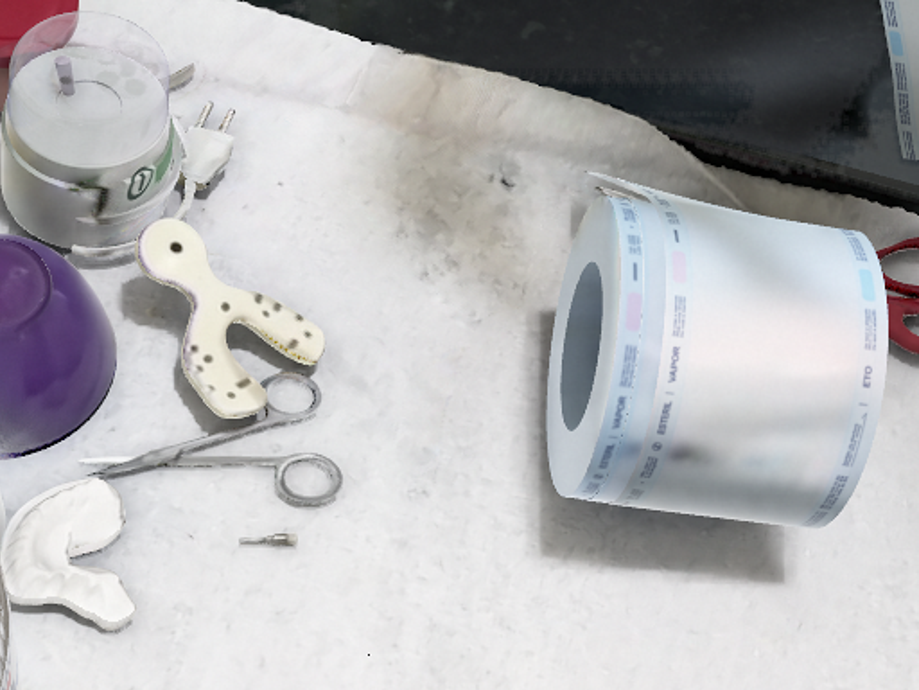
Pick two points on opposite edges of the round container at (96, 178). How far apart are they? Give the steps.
Real span ≈ 10.5 cm
Opposite edges: (2, 178), (214, 178)
Apparent span = 214 - 2 = 212 px
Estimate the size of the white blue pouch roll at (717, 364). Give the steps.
Real span ≈ 13.2 cm
Opposite edges: (690, 513), (745, 212)
Apparent span = √((745 - 690)² + (513 - 212)²) = 306 px
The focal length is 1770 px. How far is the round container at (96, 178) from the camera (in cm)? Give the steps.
Distance = focal length · real span / apparent span = 1770 · 10.5 / 212 = 87.7 cm
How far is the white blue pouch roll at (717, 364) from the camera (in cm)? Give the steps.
Distance = focal length · real span / apparent span = 1770 · 13.2 / 306 = 76.4 cm
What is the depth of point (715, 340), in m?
0.72
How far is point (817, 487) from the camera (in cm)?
74.3
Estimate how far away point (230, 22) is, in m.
0.94
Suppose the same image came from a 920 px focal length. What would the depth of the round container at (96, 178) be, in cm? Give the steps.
Distance = focal length · real span / apparent span = 920 · 10.5 / 212 = 45.6 cm
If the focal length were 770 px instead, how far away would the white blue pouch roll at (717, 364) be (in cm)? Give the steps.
Distance = focal length · real span / apparent span = 770 · 13.2 / 306 = 33.2 cm
